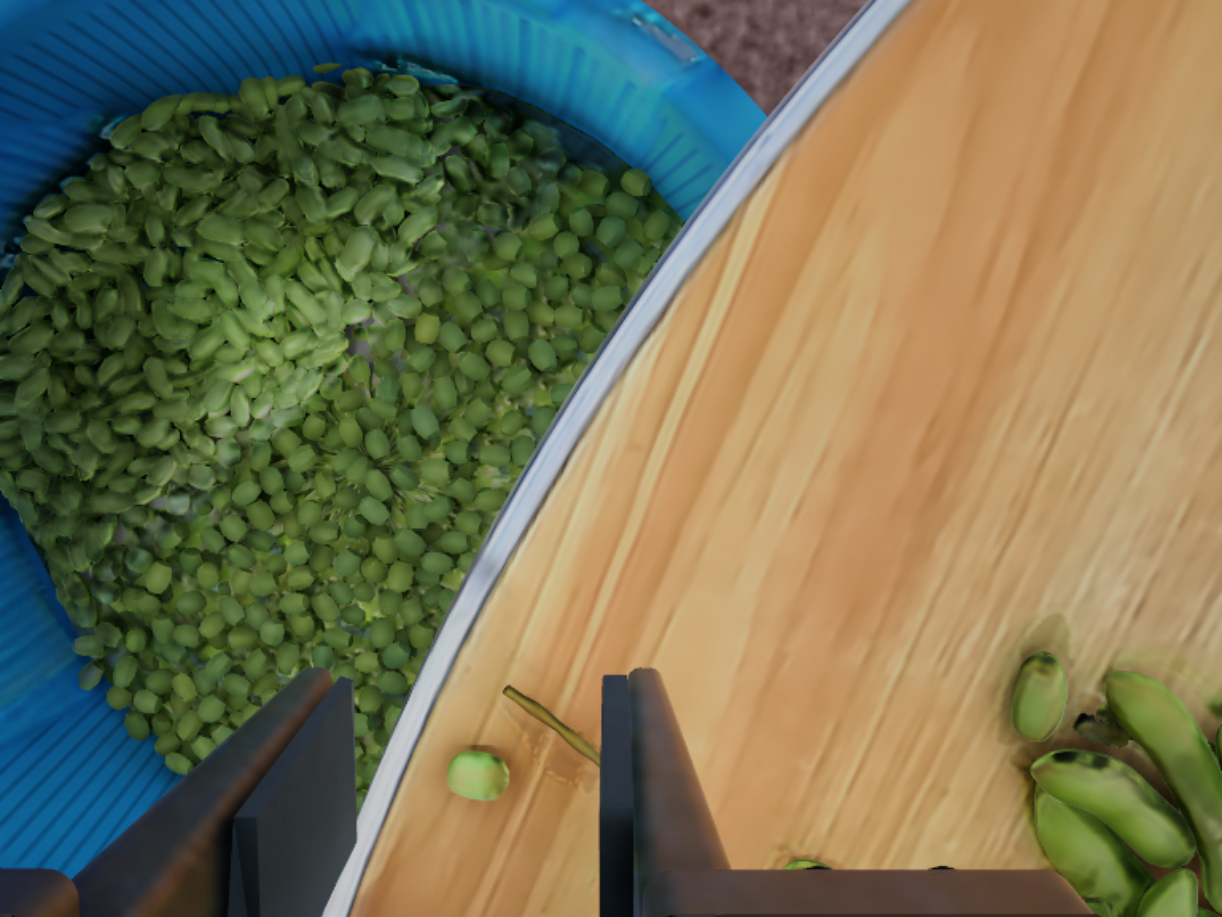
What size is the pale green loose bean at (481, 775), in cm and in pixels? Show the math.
Real size ≈ 1.4 cm
Opposite edges: (447, 771), (509, 779)
Size in the image = √((509 - 447)² + (779 - 771)²) = 63 px
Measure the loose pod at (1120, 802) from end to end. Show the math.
Real size ≈ 3.9 cm
Opposite edges: (1048, 753), (1194, 852)
Size in the image = √((1194 - 1048)² + (852 - 753)²) = 176 px
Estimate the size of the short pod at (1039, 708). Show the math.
Real size ≈ 1.9 cm
Opposite edges: (1039, 652), (1039, 741)
Size in the image = 741 - 652 = 89 px
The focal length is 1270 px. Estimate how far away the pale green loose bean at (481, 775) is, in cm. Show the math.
Depth = focal length × real size / size in the image = 1270 × 1.4 / 63 = 28.2 cm
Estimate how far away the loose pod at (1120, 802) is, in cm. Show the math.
Depth = focal length × real size / size in the image = 1270 × 3.9 / 176 = 28.1 cm
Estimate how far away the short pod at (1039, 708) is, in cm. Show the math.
Depth = focal length × real size / size in the image = 1270 × 1.9 / 89 = 27.1 cm
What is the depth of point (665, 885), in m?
0.078
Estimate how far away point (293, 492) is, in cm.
56.8
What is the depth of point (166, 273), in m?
0.549
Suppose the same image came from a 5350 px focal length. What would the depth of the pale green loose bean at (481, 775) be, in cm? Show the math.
Depth = focal length × real size / size in the image = 5350 × 1.4 / 63 = 118.9 cm
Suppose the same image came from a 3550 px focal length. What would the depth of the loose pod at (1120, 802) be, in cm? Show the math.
Depth = focal length × real size / size in the image = 3550 × 3.9 / 176 = 78.7 cm
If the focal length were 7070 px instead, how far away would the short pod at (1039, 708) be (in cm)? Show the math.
Depth = focal length × real size / size in the image = 7070 × 1.9 / 89 = 150.9 cm
